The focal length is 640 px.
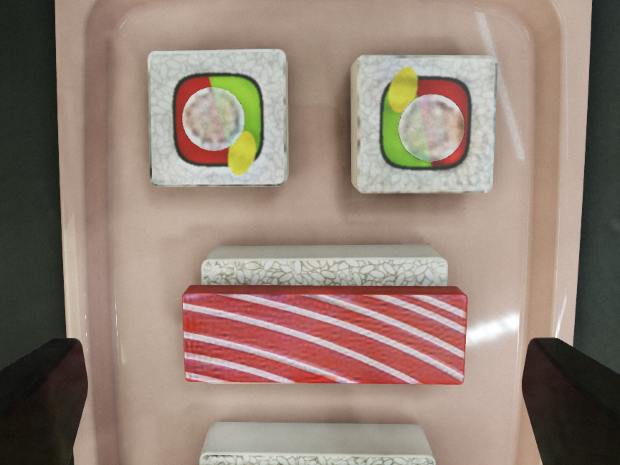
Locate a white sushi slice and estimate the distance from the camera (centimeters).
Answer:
[209,128], 17.2 centimeters

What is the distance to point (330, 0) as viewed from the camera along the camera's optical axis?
0.616 ft

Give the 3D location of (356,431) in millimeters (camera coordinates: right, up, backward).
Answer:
(15, -62, -202)

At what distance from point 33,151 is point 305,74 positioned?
0.087 m

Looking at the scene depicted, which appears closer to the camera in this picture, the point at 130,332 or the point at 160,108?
the point at 160,108

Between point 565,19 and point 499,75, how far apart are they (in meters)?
0.023

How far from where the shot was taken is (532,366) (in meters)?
0.099

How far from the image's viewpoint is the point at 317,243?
199mm

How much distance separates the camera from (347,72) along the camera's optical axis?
0.628ft

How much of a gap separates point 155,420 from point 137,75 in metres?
0.109

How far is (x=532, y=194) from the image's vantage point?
197 millimetres

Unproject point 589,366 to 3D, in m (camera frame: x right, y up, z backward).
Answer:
(0.039, -0.018, -0.090)

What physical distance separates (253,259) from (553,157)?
0.092 meters

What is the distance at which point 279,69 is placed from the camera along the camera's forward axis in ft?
0.557

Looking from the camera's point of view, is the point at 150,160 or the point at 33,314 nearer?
the point at 150,160

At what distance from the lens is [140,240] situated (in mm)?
199

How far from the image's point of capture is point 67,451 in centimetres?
9.3

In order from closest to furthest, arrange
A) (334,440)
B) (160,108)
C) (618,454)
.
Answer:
(618,454)
(160,108)
(334,440)
